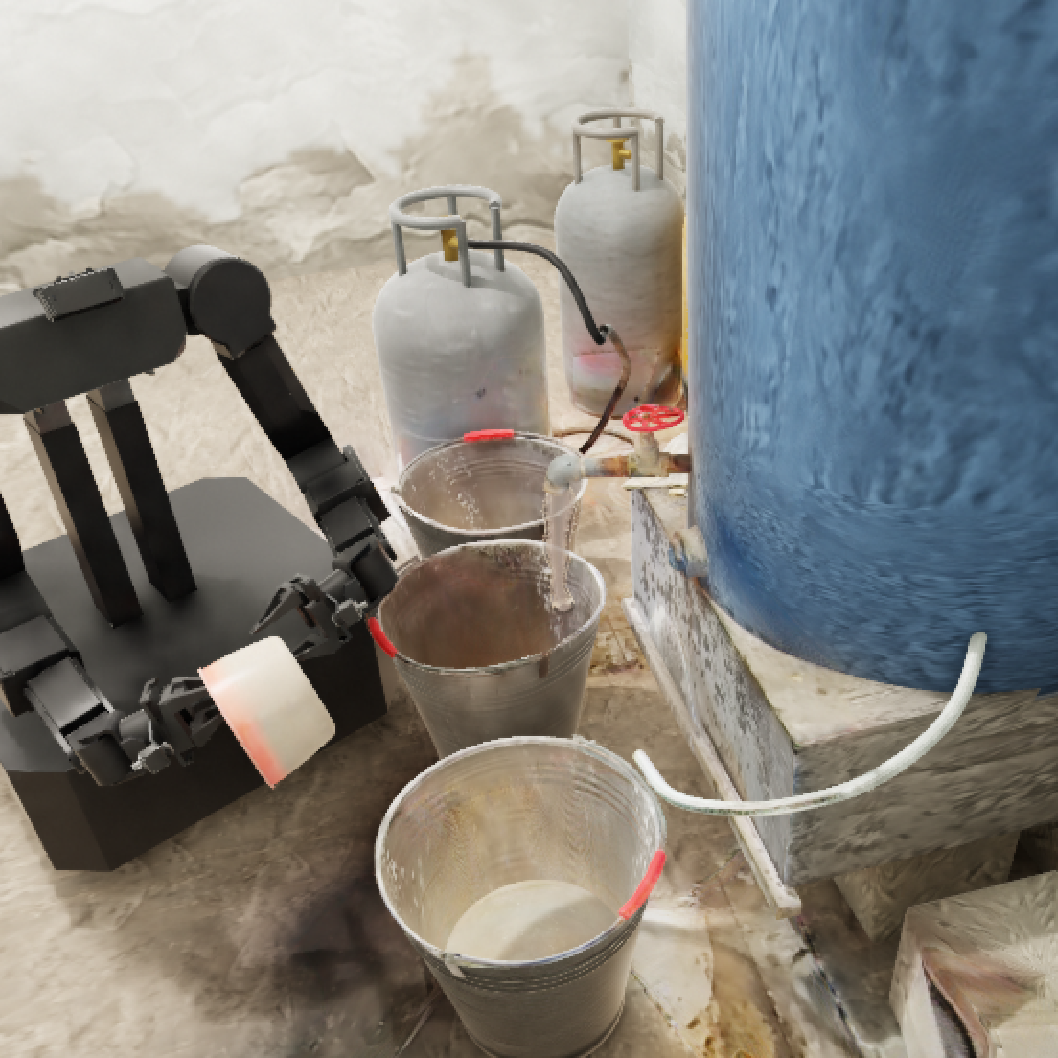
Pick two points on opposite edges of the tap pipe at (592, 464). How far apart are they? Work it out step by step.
Physical size ≈ 15.4 cm
Edge pixels: (546, 473), (666, 452)
Size in the image = √((666 − 546)² + (473 − 452)²) = 122 px
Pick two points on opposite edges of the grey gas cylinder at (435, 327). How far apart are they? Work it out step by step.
Physical size ≈ 32.7 cm
Edge pixels: (374, 338), (542, 308)
Size in the image = √((542 − 374)² + (338 − 308)²) = 171 px
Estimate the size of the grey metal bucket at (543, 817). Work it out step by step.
Physical size ≈ 37.5 cm
Edge pixels: (458, 752), (622, 1009)
Size in the image = √((622 − 458)² + (1009 − 752)²) = 305 px
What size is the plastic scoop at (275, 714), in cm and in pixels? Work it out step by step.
Physical size ≈ 14.5 cm
Edge pixels: (236, 652), (304, 760)
Size in the image = √((304 − 236)² + (760 − 652)²) = 128 px
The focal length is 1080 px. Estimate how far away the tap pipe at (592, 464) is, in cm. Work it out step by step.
Distance from the camera = focal length × physical size ÷ size in the image = 1080 × 15.4 ÷ 122 = 136.3 cm
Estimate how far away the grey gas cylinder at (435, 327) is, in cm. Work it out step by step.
Distance from the camera = focal length × physical size ÷ size in the image = 1080 × 32.7 ÷ 171 = 206.5 cm
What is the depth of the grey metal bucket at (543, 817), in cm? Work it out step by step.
Distance from the camera = focal length × physical size ÷ size in the image = 1080 × 37.5 ÷ 305 = 132.8 cm
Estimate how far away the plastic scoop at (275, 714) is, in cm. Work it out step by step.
Distance from the camera = focal length × physical size ÷ size in the image = 1080 × 14.5 ÷ 128 = 122.3 cm
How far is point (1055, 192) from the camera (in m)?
0.88
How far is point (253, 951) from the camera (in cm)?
149.8
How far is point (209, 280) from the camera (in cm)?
144.5
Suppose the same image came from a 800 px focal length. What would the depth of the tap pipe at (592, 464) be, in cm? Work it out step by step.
Distance from the camera = focal length × physical size ÷ size in the image = 800 × 15.4 ÷ 122 = 101.0 cm
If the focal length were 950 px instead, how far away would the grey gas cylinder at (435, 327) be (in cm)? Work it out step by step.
Distance from the camera = focal length × physical size ÷ size in the image = 950 × 32.7 ÷ 171 = 181.7 cm
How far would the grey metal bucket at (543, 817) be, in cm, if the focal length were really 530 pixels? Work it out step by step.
Distance from the camera = focal length × physical size ÷ size in the image = 530 × 37.5 ÷ 305 = 65.2 cm
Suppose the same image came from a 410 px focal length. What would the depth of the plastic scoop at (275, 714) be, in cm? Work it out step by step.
Distance from the camera = focal length × physical size ÷ size in the image = 410 × 14.5 ÷ 128 = 46.4 cm
